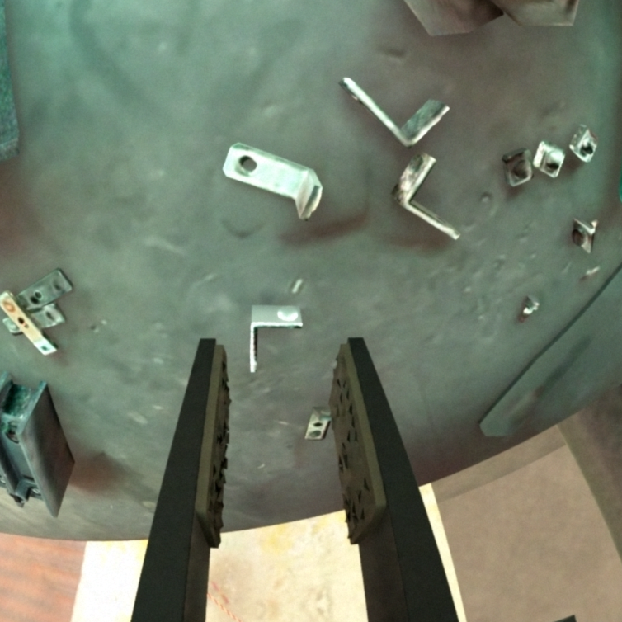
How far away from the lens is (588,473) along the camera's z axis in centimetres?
30.7

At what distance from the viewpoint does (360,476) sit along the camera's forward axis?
2.82 inches

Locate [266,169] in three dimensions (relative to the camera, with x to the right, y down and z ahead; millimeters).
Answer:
(-11, -35, 88)

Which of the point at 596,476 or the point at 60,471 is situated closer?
the point at 60,471

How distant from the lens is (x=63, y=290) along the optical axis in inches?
3.98

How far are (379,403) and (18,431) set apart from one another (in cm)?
13.0

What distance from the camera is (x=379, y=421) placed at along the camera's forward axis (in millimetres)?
75

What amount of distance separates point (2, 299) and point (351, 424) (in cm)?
12.0

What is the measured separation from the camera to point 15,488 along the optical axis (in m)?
0.126

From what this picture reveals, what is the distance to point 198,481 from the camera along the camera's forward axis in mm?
61

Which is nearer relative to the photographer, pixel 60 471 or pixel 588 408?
pixel 60 471

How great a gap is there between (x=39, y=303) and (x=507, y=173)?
6.15 inches

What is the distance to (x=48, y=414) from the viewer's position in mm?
130

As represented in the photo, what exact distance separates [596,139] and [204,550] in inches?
6.19

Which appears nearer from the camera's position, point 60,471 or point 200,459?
point 200,459

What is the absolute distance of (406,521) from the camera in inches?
2.26

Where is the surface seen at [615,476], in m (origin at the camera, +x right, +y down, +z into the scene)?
(0.311, 0.169, 0.264)

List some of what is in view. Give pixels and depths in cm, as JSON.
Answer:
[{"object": "dark ribbed terminal block", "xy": [18, 437], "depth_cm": 10.6}]
